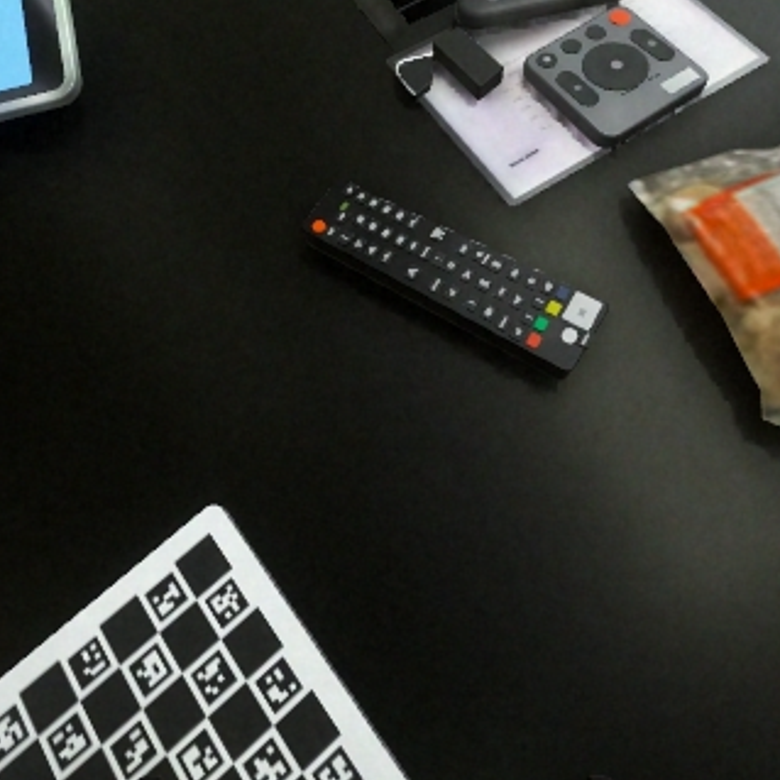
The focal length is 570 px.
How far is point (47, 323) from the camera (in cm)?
32.6
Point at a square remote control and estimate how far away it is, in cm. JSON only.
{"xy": [605, 94], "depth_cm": 34.1}
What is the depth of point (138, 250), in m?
0.342
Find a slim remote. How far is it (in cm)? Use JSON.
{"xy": [531, 6], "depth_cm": 37.5}
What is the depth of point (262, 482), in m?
0.279
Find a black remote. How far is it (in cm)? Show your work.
Position in the image: (548, 326)
Edge pixels: (315, 208), (589, 344)
Span in the image = √((589 − 315)² + (344 − 208)²) = 306 px
True span ≈ 16.1 cm
Distance = focal length × true span ÷ span in the image = 570 × 16.1 ÷ 306 = 30.0 cm
